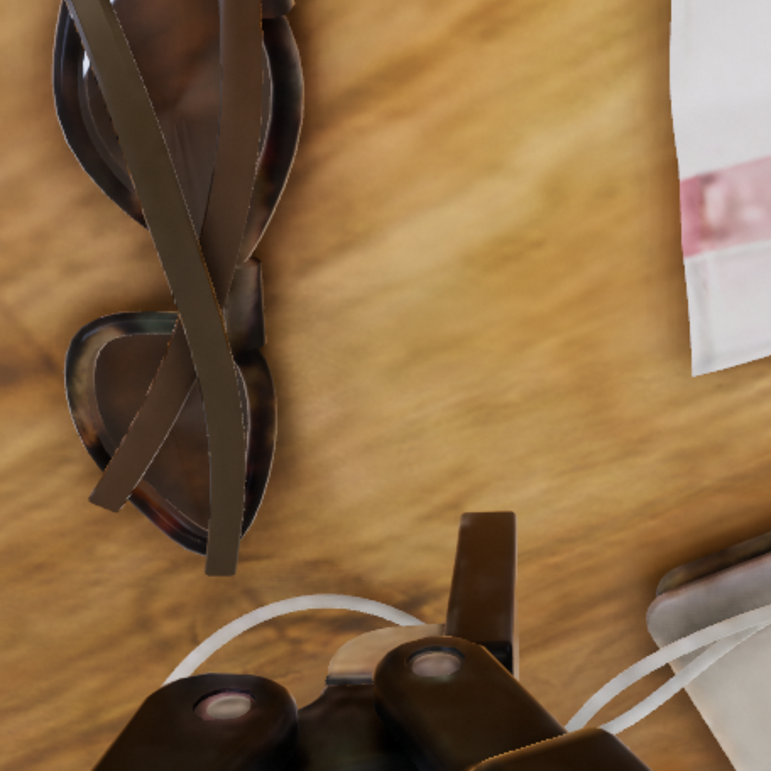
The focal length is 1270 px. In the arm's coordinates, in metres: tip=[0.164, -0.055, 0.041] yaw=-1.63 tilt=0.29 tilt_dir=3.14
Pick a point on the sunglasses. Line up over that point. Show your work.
Sunglasses: pixel (159, 401)
Spot straight below the gripper: (672, 235)
Error right in the picture ≈ -0.102 m
Error up in the picture ≈ -0.025 m
Picture right, in the arm's axes = (cos(yaw), sin(yaw)) = (cos(-1.63), sin(-1.63)) = (-0.059, -0.998)
Picture up, in the arm's axes = (-sin(yaw), cos(yaw)) = (0.998, -0.059)
Move = error right · picture right + error up · picture up = -0.102 · (-0.059, -0.998) + (-0.025) · (0.998, -0.059) = (-0.019, 0.103) m
Target = tip + move = (0.164, -0.055) + (-0.019, 0.103) = (0.145, 0.048) m
Distance to move = √((-0.019)² + 0.103²) = 0.105 m
Lined up already (within 0.02 m)? 0.105 ≥ 0.02, so no
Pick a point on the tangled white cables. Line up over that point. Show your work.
Tangled white cables: pixel (736, 624)
Spot straight below the gripper: (672, 235)
Error right in the picture ≈ 0.014 m
Error up in the picture ≈ -0.080 m
Picture right, in the arm's axes = (cos(yaw), sin(yaw)) = (cos(-1.63), sin(-1.63)) = (-0.059, -0.998)
Picture up, in the arm's axes = (-sin(yaw), cos(yaw)) = (0.998, -0.059)
Move = error right · picture right + error up · picture up = 0.014 · (-0.059, -0.998) + (-0.080) · (0.998, -0.059) = (-0.081, -0.009) m
Target = tip + move = (0.164, -0.055) + (-0.081, -0.009) = (0.083, -0.064) m
Distance to move = √((-0.081)² + (-0.009)²) = 0.081 m
Lined up already (within 0.02 m)? 0.081 ≥ 0.02, so no
